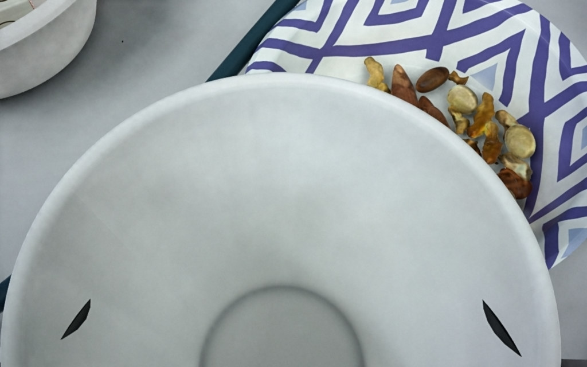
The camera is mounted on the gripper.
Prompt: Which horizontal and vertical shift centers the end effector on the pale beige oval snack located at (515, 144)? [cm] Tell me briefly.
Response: Translate 9.7cm right and 1.2cm up.

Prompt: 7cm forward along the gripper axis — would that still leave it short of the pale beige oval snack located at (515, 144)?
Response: Yes

